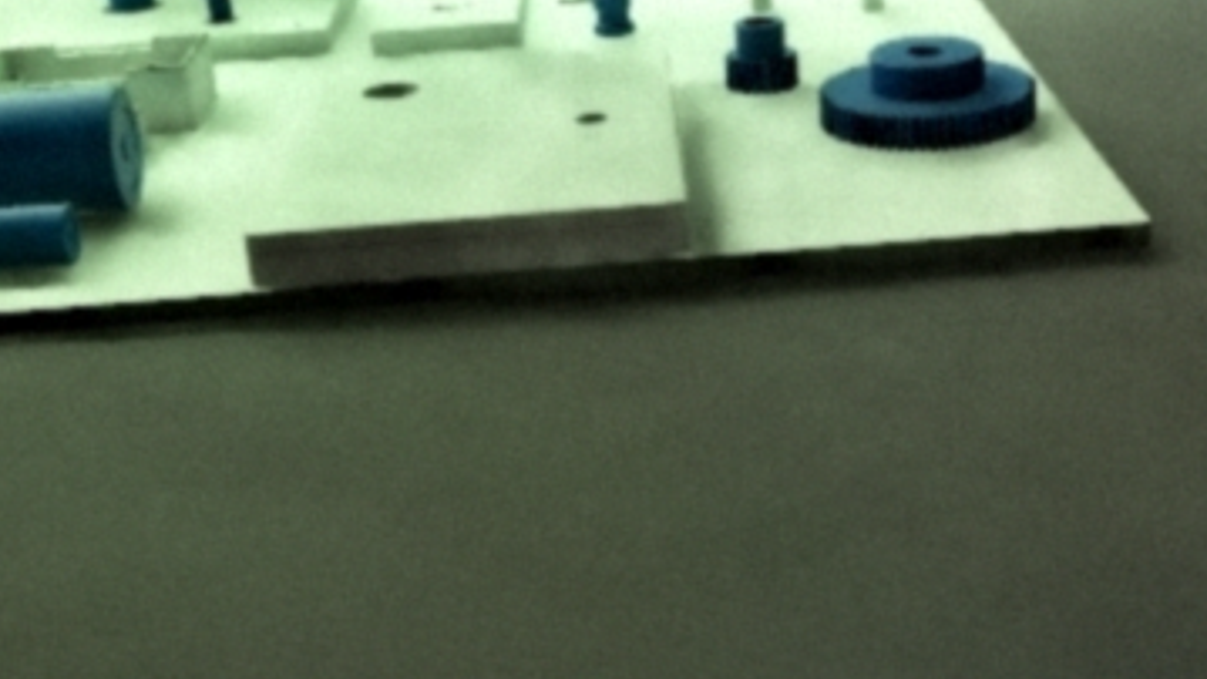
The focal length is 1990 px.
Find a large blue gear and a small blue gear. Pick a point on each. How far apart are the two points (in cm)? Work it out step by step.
Large blue gear: at (943, 109), depth: about 54.6 cm
Small blue gear: at (761, 68), depth: about 60.0 cm
Difference across the image: about 5.3 cm
Depth difference = 60.0 - 54.6 = 5.4 cm
Distance = sqrt(difference across the image^2 + depth difference^2) = sqrt(5.3^2 + 5.4^2) = 7.6 cm
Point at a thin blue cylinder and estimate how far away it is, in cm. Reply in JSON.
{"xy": [31, 247], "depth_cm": 48.8}
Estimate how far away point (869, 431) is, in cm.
40.4
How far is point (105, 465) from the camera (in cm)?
40.5
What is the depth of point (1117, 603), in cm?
33.8
